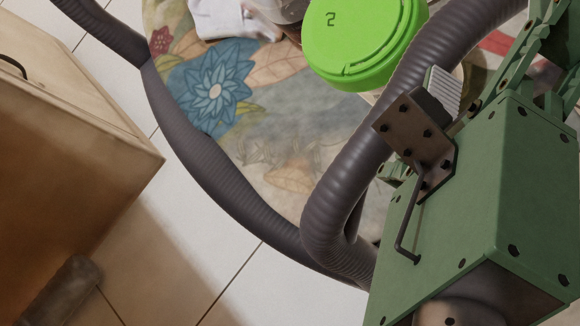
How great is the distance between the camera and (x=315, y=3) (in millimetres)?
696

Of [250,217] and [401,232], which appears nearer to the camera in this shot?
[401,232]

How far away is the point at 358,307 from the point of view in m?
1.286

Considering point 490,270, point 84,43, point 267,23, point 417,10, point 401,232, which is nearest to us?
point 490,270

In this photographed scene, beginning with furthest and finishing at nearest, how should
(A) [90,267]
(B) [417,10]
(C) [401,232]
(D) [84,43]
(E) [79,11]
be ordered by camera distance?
1. (D) [84,43]
2. (A) [90,267]
3. (E) [79,11]
4. (B) [417,10]
5. (C) [401,232]

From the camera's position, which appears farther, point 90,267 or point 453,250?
point 90,267

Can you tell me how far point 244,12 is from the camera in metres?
0.902

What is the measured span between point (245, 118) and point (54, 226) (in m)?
0.813

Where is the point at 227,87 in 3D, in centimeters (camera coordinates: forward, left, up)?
(91.4, 7.2, 8.7)

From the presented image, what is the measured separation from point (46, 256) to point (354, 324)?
0.673 m

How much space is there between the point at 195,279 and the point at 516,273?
1243 mm

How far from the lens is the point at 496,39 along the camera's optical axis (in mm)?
763

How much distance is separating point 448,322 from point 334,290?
3.398ft

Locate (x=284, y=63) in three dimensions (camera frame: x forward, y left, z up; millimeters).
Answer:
(891, 6, 112)

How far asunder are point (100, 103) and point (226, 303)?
0.517 meters

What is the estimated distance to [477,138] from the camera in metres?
0.344

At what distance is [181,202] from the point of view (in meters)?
1.573

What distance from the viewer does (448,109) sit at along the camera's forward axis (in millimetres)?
471

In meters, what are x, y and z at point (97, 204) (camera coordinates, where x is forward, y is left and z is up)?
(1.591, 0.388, -0.085)

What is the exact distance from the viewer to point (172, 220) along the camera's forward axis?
1.570 metres

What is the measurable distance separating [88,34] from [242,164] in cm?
118.0

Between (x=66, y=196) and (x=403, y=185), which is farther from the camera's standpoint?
(x=66, y=196)

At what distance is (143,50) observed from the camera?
1.029 m
